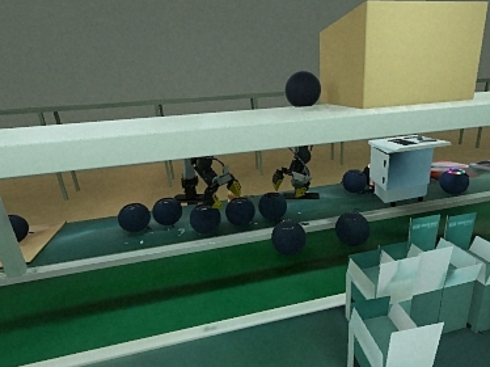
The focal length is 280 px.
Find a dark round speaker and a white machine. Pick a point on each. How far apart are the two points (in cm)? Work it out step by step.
Dark round speaker: at (299, 95), depth: about 92.7 cm
White machine: at (412, 171), depth: about 128.5 cm
Offset across the image: about 60.6 cm
Depth offset = 128.5 - 92.7 = 35.8 cm
Distance = sqrt(offset across the image^2 + depth offset^2) = sqrt(60.6^2 + 35.8^2) = 70.4 cm
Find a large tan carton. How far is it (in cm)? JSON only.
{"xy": [359, 47], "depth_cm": 73.4}
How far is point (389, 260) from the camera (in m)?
0.65
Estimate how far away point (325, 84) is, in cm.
104.0
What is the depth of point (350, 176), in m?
1.48
